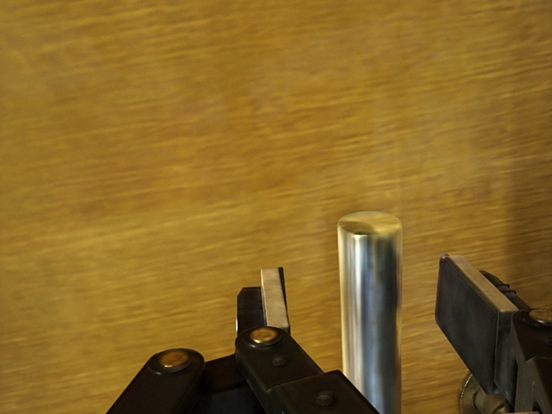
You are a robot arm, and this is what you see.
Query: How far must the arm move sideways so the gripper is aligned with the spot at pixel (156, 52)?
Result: 6.1 cm left
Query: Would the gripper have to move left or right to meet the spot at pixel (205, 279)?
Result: left
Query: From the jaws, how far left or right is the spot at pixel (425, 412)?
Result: 4.6 cm right
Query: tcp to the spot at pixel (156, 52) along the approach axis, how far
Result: about 3.7 cm
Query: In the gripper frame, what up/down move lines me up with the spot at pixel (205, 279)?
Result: 1.5 cm down
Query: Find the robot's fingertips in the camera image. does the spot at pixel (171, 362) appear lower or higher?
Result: lower
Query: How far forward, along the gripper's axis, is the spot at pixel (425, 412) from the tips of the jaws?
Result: about 6.1 cm
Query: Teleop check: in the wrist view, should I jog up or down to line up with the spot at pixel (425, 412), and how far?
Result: 8.8 cm down
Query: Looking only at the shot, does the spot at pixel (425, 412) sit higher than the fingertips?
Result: no
